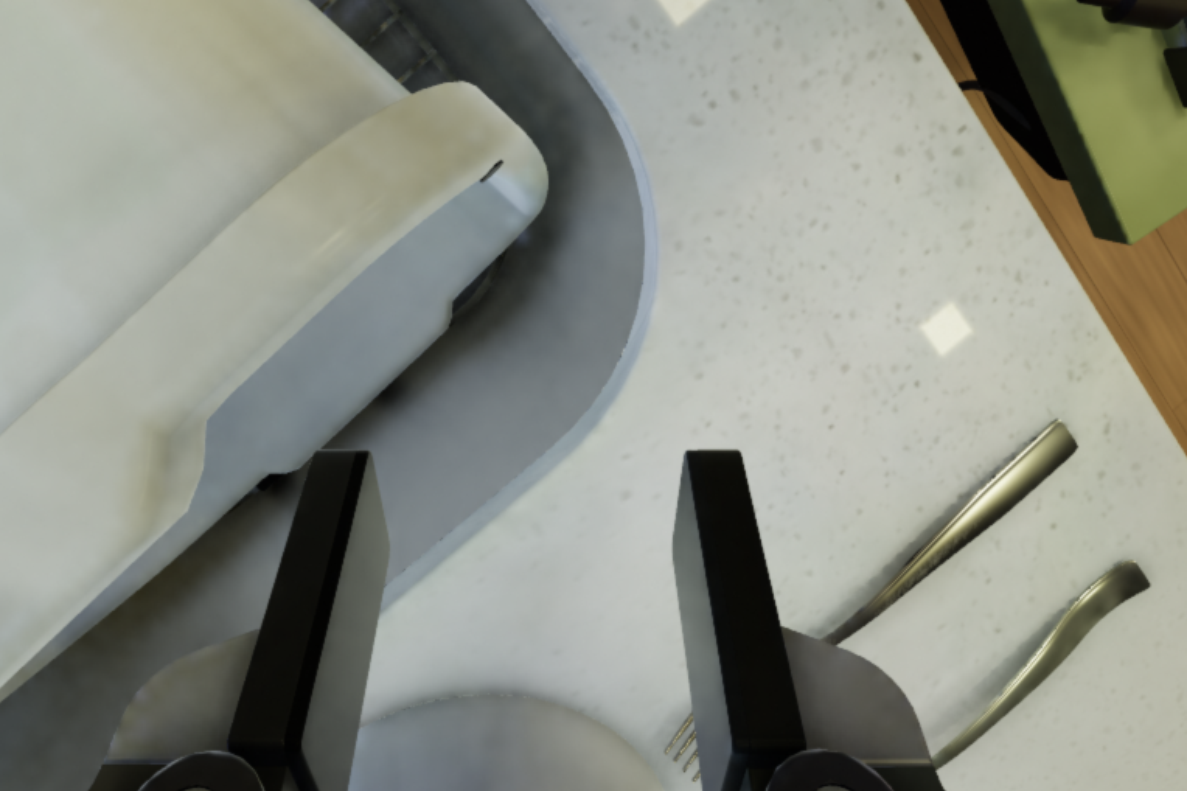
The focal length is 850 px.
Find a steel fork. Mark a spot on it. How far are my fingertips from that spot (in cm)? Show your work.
Where the fingertips would meet: pixel (529, 490), depth ≈ 11.4 cm
Steel fork: pixel (1033, 468), depth ≈ 34.0 cm
Forward = object depth − fingertip depth = 34.0 − 11.4 = 22.6 cm
Right of the fingertips ≈ 19.5 cm
Down from the fingertips ≈ 3.4 cm
Straight-line distance = √(forward² + right² + down²) = √(22.6² + 19.5² + 3.4²) = 30.0 cm
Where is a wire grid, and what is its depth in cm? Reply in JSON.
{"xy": [445, 70], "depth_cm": 48.0}
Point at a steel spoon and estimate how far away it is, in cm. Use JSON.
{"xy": [1122, 586], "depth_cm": 36.3}
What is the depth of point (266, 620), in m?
0.09
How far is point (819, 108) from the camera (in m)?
0.29
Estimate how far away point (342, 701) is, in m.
0.09
